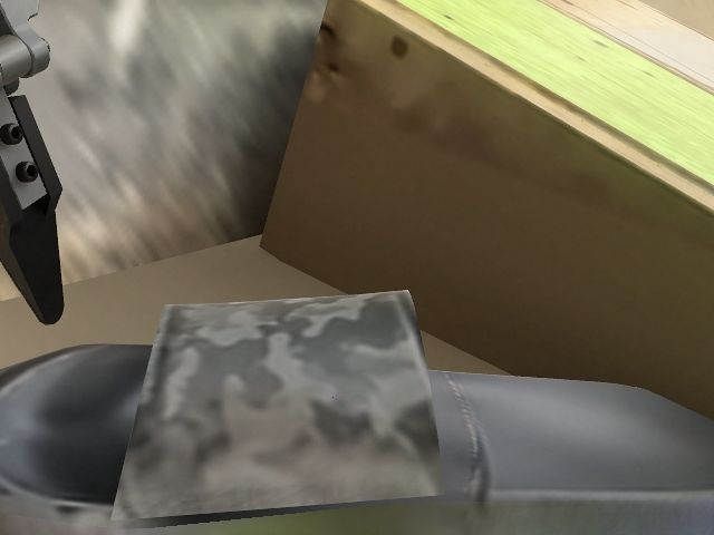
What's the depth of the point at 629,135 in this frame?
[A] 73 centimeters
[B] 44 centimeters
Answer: [B] 44 centimeters
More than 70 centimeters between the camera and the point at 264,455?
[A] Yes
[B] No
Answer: [B] No
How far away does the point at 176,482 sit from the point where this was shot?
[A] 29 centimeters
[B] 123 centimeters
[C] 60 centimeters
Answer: [A] 29 centimeters
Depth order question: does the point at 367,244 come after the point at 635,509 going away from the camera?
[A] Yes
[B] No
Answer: [A] Yes
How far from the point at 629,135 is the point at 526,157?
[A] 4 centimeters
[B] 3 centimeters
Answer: [A] 4 centimeters
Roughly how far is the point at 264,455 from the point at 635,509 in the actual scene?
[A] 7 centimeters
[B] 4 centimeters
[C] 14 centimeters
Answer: [C] 14 centimeters
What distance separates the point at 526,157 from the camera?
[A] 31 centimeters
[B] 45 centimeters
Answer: [B] 45 centimeters
